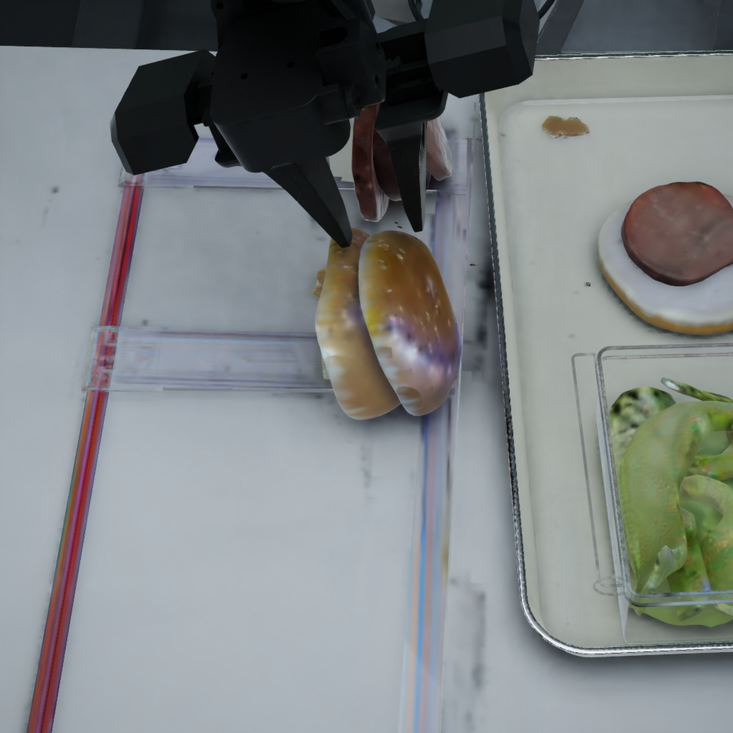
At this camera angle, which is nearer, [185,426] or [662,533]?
[662,533]

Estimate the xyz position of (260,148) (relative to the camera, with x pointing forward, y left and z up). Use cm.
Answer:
(69.5, 4.2, 8.7)

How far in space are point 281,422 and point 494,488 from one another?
0.360 ft

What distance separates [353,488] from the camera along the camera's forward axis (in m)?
0.833

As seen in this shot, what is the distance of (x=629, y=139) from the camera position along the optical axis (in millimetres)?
961

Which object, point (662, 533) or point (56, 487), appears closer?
point (662, 533)

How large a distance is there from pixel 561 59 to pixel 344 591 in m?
0.339

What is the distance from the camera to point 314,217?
79.5cm

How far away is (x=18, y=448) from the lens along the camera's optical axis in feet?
2.790

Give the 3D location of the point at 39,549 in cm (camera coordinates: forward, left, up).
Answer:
(81.7, 15.2, -8.5)

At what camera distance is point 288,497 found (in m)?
0.831

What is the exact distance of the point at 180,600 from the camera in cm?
79.9

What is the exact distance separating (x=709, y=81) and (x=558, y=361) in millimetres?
209

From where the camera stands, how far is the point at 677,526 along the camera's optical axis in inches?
30.67

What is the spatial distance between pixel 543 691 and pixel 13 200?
15.66 inches

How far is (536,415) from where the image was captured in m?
0.853

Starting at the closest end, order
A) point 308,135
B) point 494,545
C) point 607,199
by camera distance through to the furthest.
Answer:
point 308,135 < point 494,545 < point 607,199
